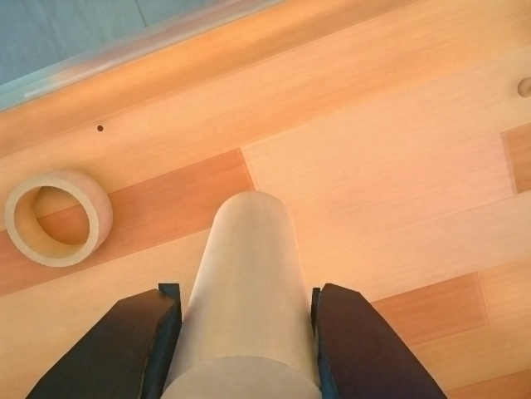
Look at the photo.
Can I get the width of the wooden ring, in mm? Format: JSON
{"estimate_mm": 43}
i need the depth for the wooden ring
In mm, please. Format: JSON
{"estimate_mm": 189}
